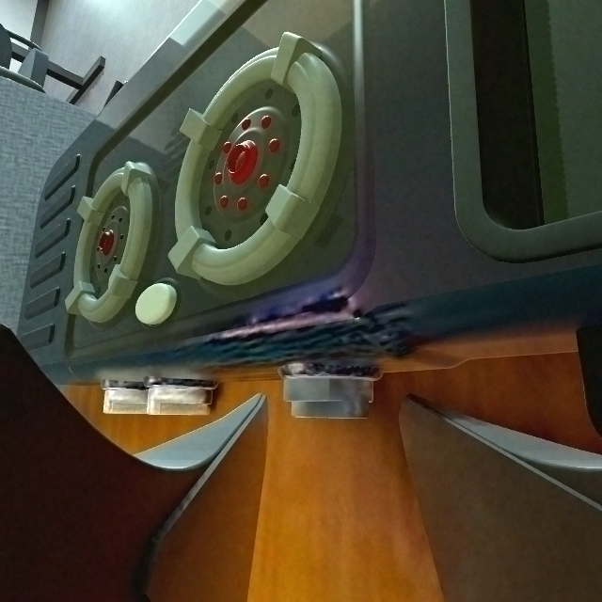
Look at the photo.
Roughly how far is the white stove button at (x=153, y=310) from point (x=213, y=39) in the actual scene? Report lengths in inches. 4.7 in
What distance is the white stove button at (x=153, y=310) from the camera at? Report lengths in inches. 7.2 in
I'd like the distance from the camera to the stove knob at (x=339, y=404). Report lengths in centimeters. 13.2 cm
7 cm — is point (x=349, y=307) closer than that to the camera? Nope
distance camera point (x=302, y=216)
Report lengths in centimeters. 12.7 cm
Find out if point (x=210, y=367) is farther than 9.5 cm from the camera Yep
